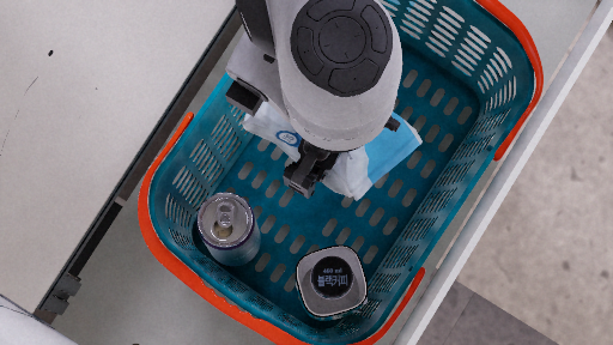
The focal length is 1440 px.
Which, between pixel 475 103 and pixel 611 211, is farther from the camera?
pixel 611 211

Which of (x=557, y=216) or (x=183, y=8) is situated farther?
(x=557, y=216)

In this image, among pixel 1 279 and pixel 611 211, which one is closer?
pixel 1 279

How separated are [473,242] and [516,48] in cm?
44.0

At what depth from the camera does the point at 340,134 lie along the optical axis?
1.07m

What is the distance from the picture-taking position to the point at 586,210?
219.6 centimetres

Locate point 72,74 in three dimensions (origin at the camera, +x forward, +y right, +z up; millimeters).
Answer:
(1416, -231, 96)

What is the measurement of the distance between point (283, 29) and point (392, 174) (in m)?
0.58

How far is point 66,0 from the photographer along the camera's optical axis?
1.43 meters

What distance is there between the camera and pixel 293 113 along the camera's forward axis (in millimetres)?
1071

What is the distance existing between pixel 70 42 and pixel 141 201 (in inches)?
7.68

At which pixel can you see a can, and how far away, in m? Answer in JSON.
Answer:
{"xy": [242, 236], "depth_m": 1.375}

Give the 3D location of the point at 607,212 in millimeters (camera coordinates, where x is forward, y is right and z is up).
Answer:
(2195, 460, -61)

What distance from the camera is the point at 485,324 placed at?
217.0cm

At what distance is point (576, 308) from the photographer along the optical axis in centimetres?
217.1

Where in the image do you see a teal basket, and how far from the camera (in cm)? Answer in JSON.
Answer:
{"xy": [254, 285], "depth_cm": 151.9}

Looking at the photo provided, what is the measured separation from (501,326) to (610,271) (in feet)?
0.61

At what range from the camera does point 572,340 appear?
2.16 meters

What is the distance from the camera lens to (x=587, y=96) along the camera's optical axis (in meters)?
2.23
